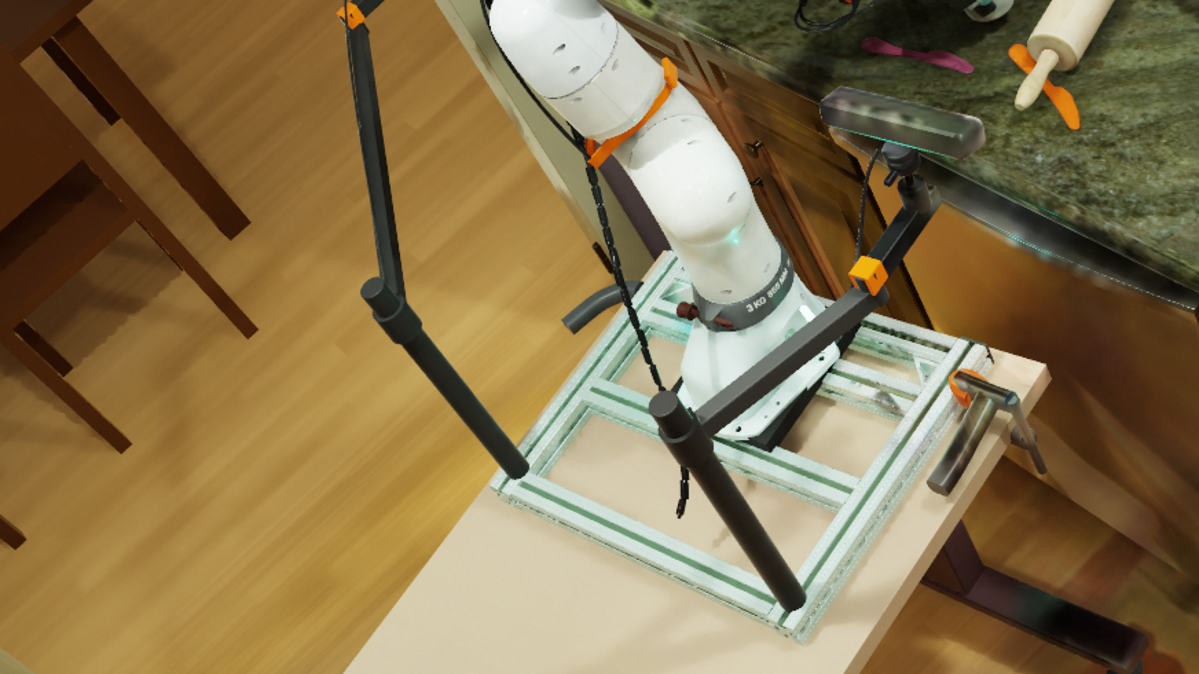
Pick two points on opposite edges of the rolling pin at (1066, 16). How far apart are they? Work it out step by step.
Physical span ≈ 6.1 cm
Edge pixels: (1049, 6), (1094, 32)
Apparent span = sqrt((1094 - 1049)^2 + (32 - 6)^2) = 52 px
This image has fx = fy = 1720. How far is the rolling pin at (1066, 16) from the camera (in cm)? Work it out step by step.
Distance from the camera = focal length * physical span / apparent span = 1720 * 6.1 / 52 = 201.8 cm
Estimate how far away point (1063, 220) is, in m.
1.937
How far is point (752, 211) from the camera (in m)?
1.942
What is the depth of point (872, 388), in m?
2.054
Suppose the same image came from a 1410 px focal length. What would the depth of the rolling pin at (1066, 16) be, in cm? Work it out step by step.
Distance from the camera = focal length * physical span / apparent span = 1410 * 6.1 / 52 = 165.4 cm
